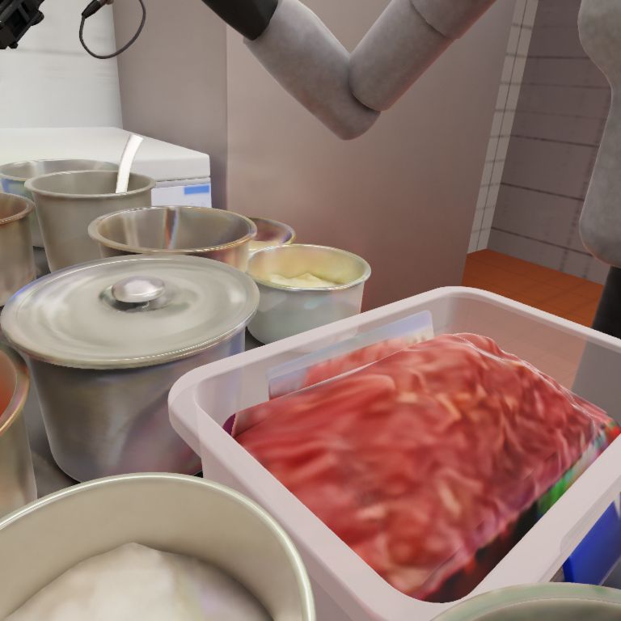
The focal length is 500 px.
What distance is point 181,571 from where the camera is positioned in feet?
0.666

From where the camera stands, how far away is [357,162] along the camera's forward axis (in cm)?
157.9

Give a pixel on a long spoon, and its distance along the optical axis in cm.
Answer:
(135, 143), 64.3 cm

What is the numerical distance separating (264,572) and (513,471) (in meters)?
0.116

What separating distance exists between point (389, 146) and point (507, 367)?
1.504 m

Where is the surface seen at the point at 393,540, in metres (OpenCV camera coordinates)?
(0.033, 0.091, 0.201)

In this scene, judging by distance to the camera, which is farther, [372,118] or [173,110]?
[173,110]

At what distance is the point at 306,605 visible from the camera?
0.492 ft

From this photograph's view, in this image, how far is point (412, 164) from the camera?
175.1 centimetres

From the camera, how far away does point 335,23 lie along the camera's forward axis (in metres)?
1.343

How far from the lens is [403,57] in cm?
58.3

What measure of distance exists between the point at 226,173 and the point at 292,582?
123.3cm

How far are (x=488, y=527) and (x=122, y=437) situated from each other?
0.606 ft

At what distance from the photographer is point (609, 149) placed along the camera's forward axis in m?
0.420

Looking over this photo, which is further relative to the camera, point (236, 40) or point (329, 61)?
point (236, 40)

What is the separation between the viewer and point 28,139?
1283mm

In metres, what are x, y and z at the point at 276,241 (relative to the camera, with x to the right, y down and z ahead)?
(-0.043, -0.086, 0.631)

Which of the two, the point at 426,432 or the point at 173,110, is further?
the point at 173,110
